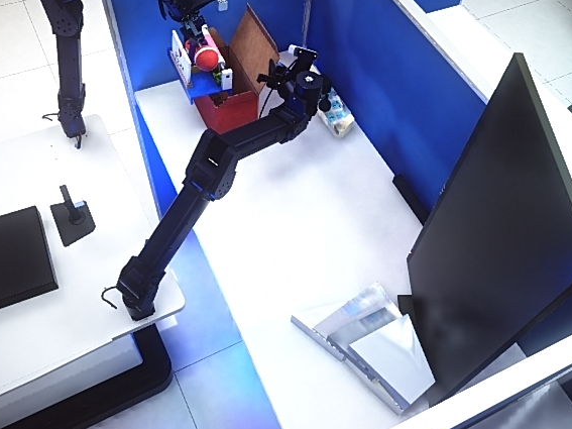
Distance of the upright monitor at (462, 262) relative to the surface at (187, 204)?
0.54 m
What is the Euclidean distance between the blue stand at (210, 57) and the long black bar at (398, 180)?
0.60 m
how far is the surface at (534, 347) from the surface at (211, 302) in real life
1.19 m
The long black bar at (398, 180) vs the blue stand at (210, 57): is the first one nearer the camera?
nope
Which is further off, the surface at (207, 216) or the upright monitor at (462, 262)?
the surface at (207, 216)
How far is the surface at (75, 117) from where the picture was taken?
1.41 m
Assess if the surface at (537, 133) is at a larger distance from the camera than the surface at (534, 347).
nope
